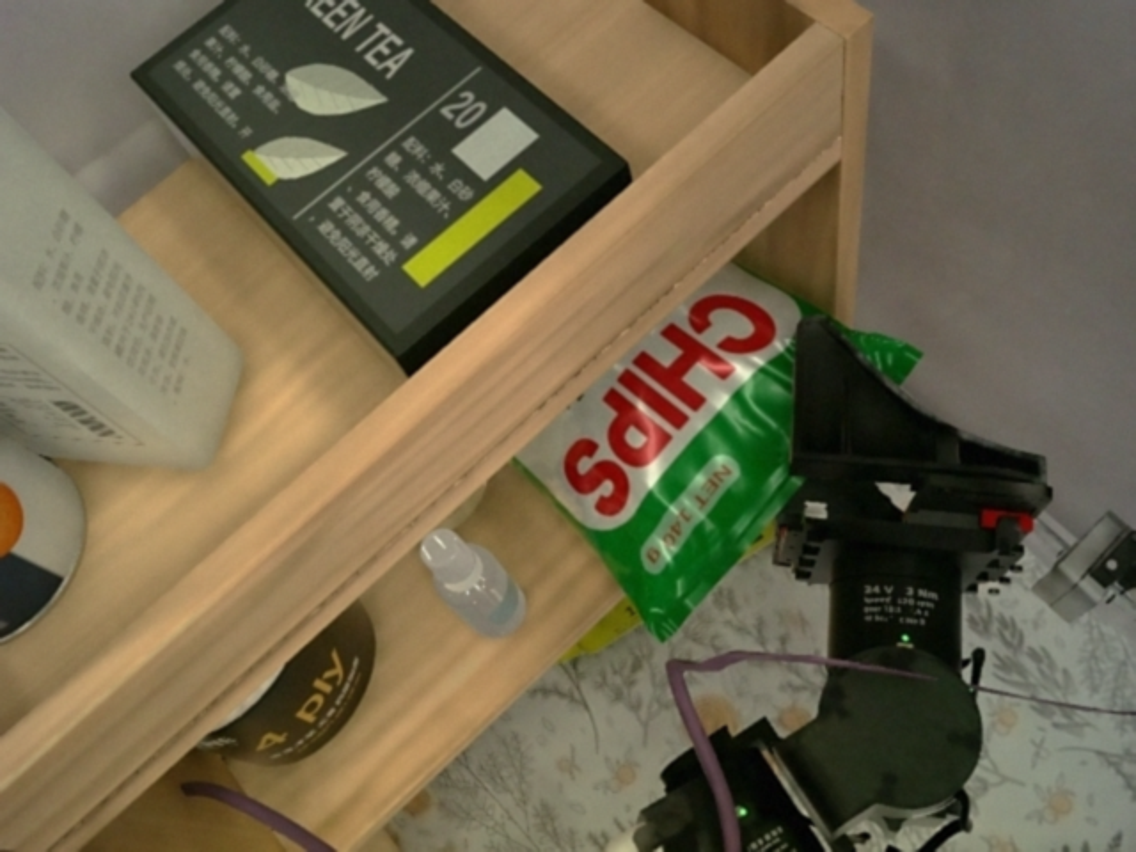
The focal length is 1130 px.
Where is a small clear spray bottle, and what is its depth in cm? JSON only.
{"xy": [489, 604], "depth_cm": 54.1}
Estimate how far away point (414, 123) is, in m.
0.40
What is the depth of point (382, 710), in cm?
58.7
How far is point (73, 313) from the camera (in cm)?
33.2
